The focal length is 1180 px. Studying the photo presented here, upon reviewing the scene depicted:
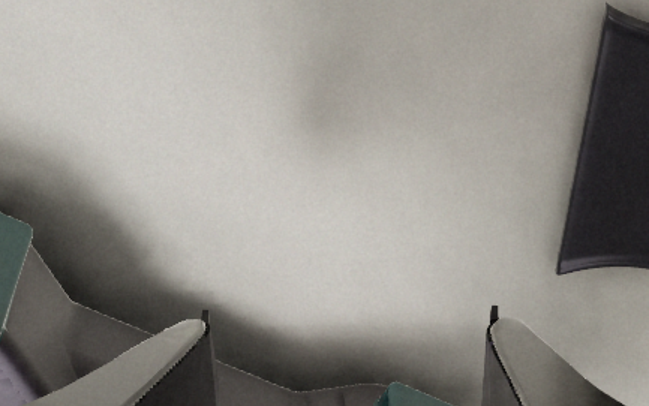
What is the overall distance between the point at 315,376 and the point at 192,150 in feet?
0.18

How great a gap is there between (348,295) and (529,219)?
0.114 ft

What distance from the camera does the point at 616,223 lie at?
7.22 inches

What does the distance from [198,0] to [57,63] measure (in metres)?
0.02

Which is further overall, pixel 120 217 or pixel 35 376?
pixel 120 217

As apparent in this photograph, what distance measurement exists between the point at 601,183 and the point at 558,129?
0.037 feet

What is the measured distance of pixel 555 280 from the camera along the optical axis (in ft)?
0.65

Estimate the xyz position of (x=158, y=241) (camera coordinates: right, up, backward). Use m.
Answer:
(-0.027, -0.006, -0.196)

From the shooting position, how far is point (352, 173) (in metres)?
0.18

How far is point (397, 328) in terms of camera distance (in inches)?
8.14

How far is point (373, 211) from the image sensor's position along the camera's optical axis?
18.9 centimetres

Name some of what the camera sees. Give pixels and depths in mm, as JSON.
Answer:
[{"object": "dark grey battery cover", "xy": [642, 144], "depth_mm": 173}]

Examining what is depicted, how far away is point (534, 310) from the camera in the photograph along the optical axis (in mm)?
202

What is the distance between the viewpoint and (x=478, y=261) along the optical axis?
0.20 m

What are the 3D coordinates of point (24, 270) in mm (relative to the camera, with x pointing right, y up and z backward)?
(-46, -11, -186)

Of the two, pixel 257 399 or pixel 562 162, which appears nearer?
pixel 562 162

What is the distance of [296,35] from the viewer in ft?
0.55
